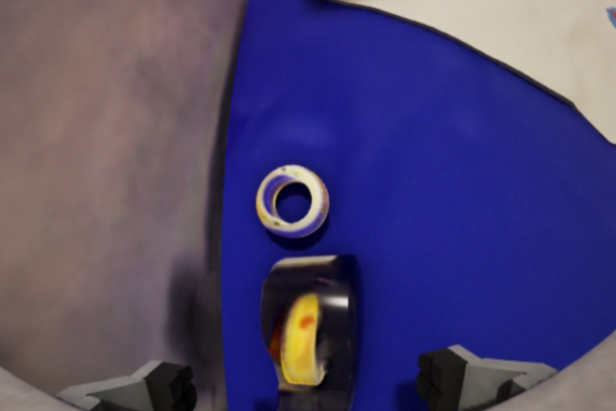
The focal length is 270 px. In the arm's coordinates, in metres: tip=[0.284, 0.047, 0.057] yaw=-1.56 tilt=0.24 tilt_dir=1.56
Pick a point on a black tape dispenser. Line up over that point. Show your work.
Black tape dispenser: pixel (305, 297)
Going straight down, the gripper lands at: (324, 342)
Offset right in the picture ~ -0.008 m
Offset up in the picture ~ 0.022 m
Picture right, in the arm's axes = (cos(yaw), sin(yaw)) = (cos(-1.56), sin(-1.56)) = (0.011, -1.000)
Picture up, in the arm's axes = (-sin(yaw), cos(yaw)) = (1.000, 0.011)
Move = offset right * picture right + offset up * picture up = -0.008 * (0.011, -1.000) + 0.022 * (1.000, 0.011) = (0.022, 0.008) m
Goal = tip + move = (0.284, 0.047) + (0.022, 0.008) = (0.306, 0.055) m
Distance to move = sqrt(0.022**2 + 0.008**2) = 0.023 m
Lined up already (within 0.02 m)? 0.023 >= 0.02, so no
